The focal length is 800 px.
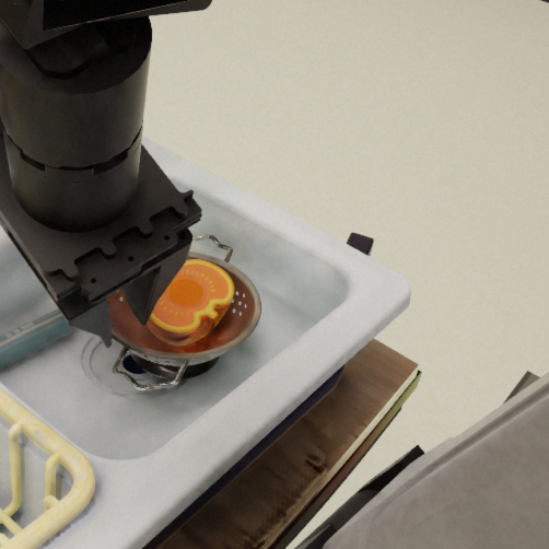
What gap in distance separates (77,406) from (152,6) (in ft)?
0.86

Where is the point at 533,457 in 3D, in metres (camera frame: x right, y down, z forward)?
(0.060, 0.043, 0.187)

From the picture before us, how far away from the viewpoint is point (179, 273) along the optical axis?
0.49 meters

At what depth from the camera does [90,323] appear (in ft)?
1.27

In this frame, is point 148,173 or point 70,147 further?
point 148,173

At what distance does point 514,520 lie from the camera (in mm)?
199

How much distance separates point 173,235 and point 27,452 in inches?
4.71

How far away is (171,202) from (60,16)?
13.6cm

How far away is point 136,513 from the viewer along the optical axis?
336 millimetres

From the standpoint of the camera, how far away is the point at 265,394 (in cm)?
40.2

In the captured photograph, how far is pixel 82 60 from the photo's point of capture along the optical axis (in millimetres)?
266

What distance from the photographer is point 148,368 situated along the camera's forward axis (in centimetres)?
48.5

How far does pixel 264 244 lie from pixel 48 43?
280 mm

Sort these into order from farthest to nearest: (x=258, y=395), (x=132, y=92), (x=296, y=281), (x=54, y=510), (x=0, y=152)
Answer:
(x=296, y=281) > (x=258, y=395) > (x=0, y=152) > (x=54, y=510) > (x=132, y=92)

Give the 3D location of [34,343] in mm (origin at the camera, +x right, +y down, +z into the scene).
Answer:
(-144, 42, 475)

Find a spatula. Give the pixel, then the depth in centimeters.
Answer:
[54,326], 48.3 centimeters

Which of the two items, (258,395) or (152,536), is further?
(258,395)

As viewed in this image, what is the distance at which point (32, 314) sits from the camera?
1.675 ft
